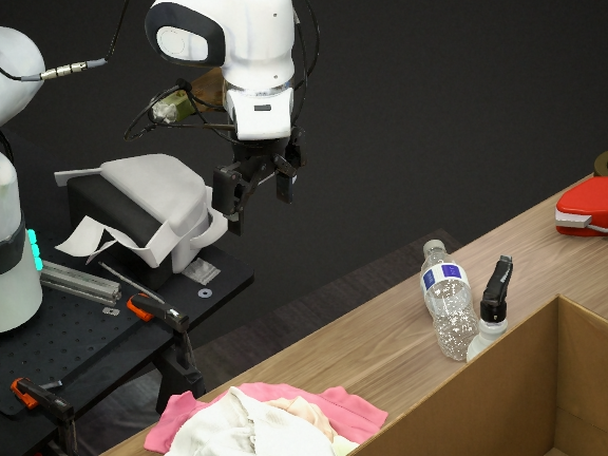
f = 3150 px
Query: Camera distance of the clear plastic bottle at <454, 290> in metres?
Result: About 4.24 m
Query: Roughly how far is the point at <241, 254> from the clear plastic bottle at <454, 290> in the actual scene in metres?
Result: About 1.29 m
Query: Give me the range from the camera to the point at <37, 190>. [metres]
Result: About 4.46 m
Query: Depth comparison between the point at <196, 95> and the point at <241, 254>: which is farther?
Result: The point at <241, 254>
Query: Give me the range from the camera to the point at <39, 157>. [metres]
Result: About 4.51 m
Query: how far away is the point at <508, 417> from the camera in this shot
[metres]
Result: About 3.94 m
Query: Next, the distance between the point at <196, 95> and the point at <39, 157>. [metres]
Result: About 0.72 m
